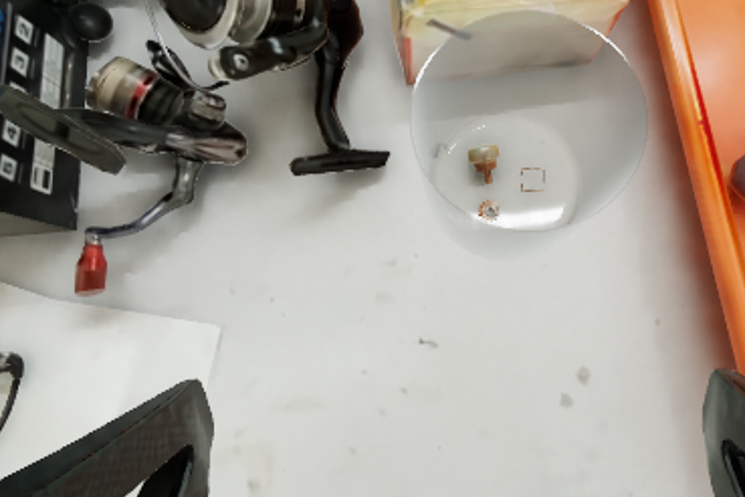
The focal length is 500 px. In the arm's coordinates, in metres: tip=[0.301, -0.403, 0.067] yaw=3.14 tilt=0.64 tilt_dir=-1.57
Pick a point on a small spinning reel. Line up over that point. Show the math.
Small spinning reel: pixel (91, 134)
Going straight down, the gripper lands at: (453, 355)
Offset right in the picture: about -0.153 m
Offset up in the picture: about 0.100 m
Picture right, in the arm's axes = (cos(yaw), sin(yaw)) = (cos(3.14), sin(3.14)) = (-1.000, 0.002)
Picture up, in the arm's axes = (-sin(yaw), cos(yaw)) = (-0.002, -1.000)
Move = offset right * picture right + offset up * picture up = -0.153 * (-1.000, 0.002) + 0.100 * (-0.002, -1.000) = (0.153, -0.100) m
New position = tip + move = (0.301, -0.403) + (0.153, -0.100) = (0.454, -0.503) m
Distance to move = sqrt(0.153^2 + (-0.100)^2) = 0.183 m
Lined up before moving (within 0.02 m)? 0.183 >= 0.02, so no
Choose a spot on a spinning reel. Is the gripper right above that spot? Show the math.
Spinning reel: pixel (291, 27)
Going straight down, the gripper lands at: (453, 355)
Offset right in the picture: about -0.068 m
Offset up in the picture: about 0.150 m
Picture right, in the arm's axes = (cos(yaw), sin(yaw)) = (cos(3.14), sin(3.14)) = (-1.000, 0.002)
Picture up, in the arm's axes = (-sin(yaw), cos(yaw)) = (-0.002, -1.000)
Move = offset right * picture right + offset up * picture up = -0.068 * (-1.000, 0.002) + 0.150 * (-0.002, -1.000) = (0.068, -0.150) m
New position = tip + move = (0.301, -0.403) + (0.068, -0.150) = (0.369, -0.553) m
Distance to move = sqrt(0.068^2 + (-0.150)^2) = 0.165 m
Lined up (within 0.02 m)? 0.165 >= 0.02, so no
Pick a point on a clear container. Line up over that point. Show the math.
Clear container: pixel (525, 89)
Going straight down, the gripper lands at: (453, 355)
Offset right in the picture: about 0.039 m
Offset up in the picture: about 0.123 m
Picture right, in the arm's axes = (cos(yaw), sin(yaw)) = (cos(3.14), sin(3.14)) = (-1.000, 0.002)
Picture up, in the arm's axes = (-sin(yaw), cos(yaw)) = (-0.002, -1.000)
Move = offset right * picture right + offset up * picture up = 0.039 * (-1.000, 0.002) + 0.123 * (-0.002, -1.000) = (-0.039, -0.123) m
New position = tip + move = (0.301, -0.403) + (-0.039, -0.123) = (0.262, -0.526) m
Distance to move = sqrt((-0.039)^2 + (-0.123)^2) = 0.129 m
Lined up before moving (within 0.02 m)? 0.129 >= 0.02, so no
